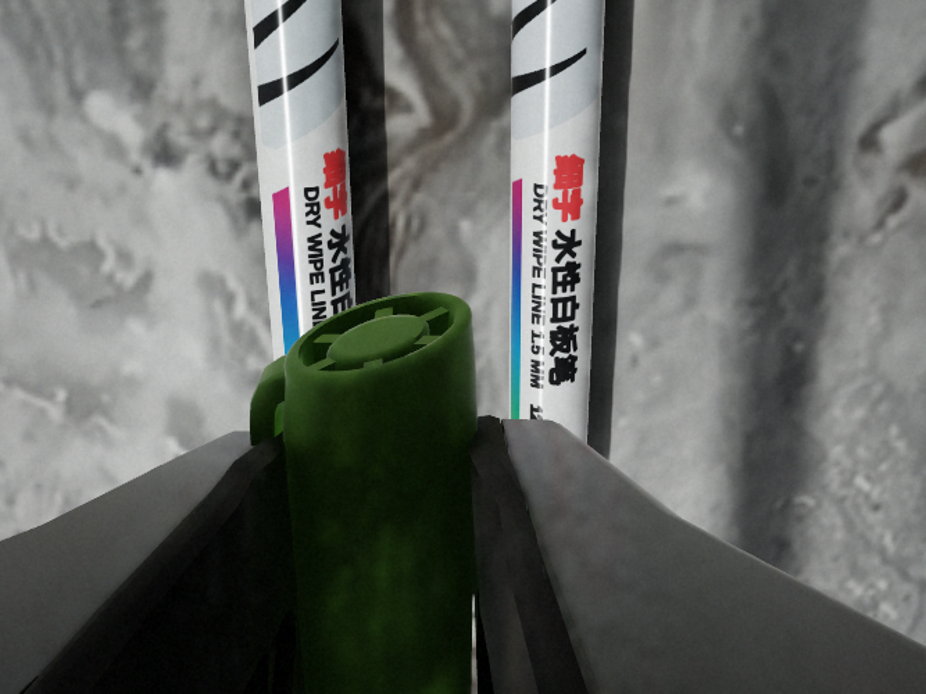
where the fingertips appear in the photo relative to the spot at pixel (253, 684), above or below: Above.
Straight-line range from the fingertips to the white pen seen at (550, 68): 6.7 cm.
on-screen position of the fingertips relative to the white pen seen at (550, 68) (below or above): Below.
